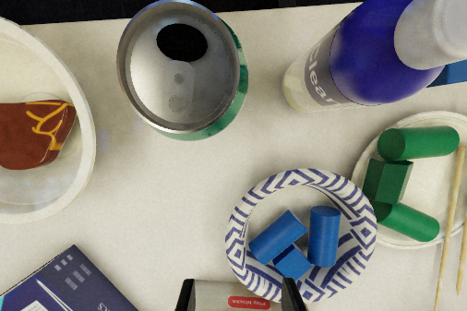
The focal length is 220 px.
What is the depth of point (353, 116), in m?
0.22
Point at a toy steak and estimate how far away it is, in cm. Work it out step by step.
Location: (29, 130)
Edge pixels: (29, 101), (33, 168)
Size in pixels = √((33 − 29)² + (168 − 101)²) = 67 px
True size ≈ 6.0 cm
Depth = focal length × true size ÷ size in pixels = 220 × 6.0 ÷ 67 = 19.7 cm
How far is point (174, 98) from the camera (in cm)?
10.5
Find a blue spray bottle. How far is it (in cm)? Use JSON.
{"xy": [411, 37], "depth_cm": 7.5}
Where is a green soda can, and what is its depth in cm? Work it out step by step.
Location: (158, 77)
Edge pixels: (137, 114), (227, 25)
Size in pixels = √((227 − 137)² + (114 − 25)²) = 127 px
True size ≈ 5.6 cm
Depth = focal length × true size ÷ size in pixels = 220 × 5.6 ÷ 127 = 9.7 cm
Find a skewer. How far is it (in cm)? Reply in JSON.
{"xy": [449, 235], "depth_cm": 23.5}
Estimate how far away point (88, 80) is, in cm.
21.4
